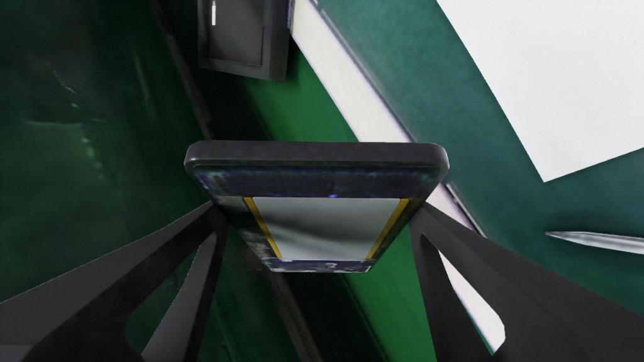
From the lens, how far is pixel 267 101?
430 mm

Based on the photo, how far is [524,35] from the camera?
17.9cm

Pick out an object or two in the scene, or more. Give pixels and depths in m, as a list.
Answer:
- white rail [355, 109]: 0.287 m

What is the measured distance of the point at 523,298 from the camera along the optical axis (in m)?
0.055

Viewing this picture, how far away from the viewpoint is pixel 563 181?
180mm

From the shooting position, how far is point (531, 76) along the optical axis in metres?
0.180

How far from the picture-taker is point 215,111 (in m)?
0.569

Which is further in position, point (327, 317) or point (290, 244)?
point (327, 317)

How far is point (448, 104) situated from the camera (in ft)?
0.732

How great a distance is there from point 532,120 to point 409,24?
0.405ft

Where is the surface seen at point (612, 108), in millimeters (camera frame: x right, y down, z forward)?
(161, -40, 156)

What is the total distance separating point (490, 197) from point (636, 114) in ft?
0.290

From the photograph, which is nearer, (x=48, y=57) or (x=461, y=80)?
(x=461, y=80)

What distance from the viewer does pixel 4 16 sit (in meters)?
0.542

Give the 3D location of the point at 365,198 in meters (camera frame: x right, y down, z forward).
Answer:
(0.015, 0.006, 0.097)

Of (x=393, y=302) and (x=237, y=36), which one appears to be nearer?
(x=393, y=302)

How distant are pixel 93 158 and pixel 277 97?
0.340m

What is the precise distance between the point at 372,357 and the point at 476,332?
315 mm
